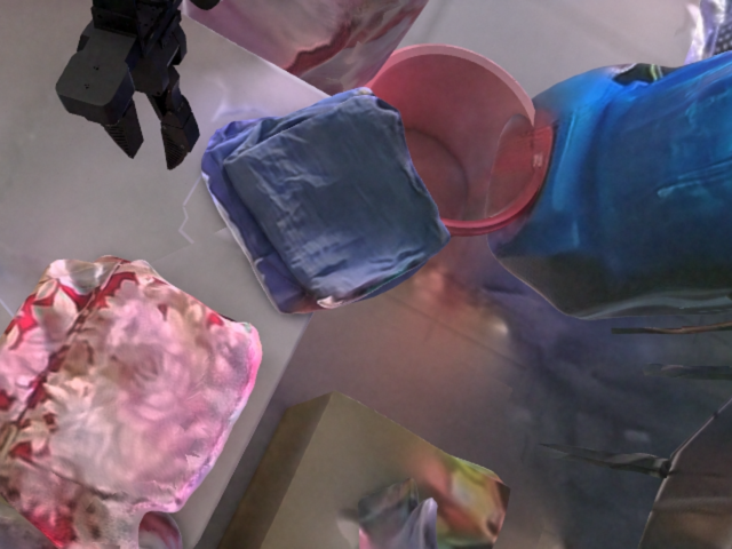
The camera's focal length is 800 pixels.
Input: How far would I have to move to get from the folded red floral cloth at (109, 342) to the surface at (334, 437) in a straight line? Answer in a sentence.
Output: The 3D distance between the folded red floral cloth at (109, 342) and the surface at (334, 437) comes to 0.47 m.
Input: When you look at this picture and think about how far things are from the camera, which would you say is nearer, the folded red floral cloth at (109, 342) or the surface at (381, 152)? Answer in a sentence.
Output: In this photo, of the folded red floral cloth at (109, 342) and the surface at (381, 152), the one closer to the camera is the folded red floral cloth at (109, 342).
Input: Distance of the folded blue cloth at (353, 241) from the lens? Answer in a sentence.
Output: In this image, the depth of the folded blue cloth at (353, 241) is roughly 0.96 m.
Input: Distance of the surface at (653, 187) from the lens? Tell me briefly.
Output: The scene depth at the surface at (653, 187) is 1.39 m.
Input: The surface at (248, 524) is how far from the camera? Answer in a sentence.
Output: As far as I can tell, the surface at (248, 524) is 1.32 m from the camera.
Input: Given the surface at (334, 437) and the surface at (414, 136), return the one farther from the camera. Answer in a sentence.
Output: In this photo, of the surface at (334, 437) and the surface at (414, 136), the more distant one is the surface at (414, 136).
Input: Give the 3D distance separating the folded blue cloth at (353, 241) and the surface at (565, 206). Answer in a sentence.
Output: As the crow flies, the folded blue cloth at (353, 241) to the surface at (565, 206) is 0.72 m.
